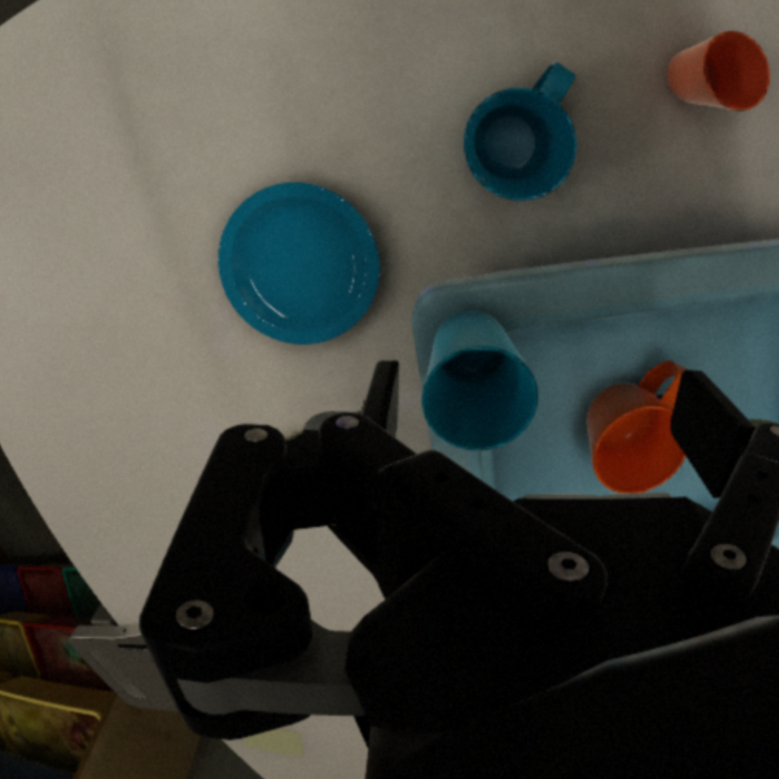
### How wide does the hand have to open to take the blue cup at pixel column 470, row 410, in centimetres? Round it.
4 centimetres.

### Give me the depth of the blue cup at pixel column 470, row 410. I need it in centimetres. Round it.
22 centimetres.

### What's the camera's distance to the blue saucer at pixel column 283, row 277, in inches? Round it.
13 inches.

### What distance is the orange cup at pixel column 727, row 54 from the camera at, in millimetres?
246 millimetres.

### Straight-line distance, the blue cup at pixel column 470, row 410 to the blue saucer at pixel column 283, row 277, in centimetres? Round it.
16 centimetres.

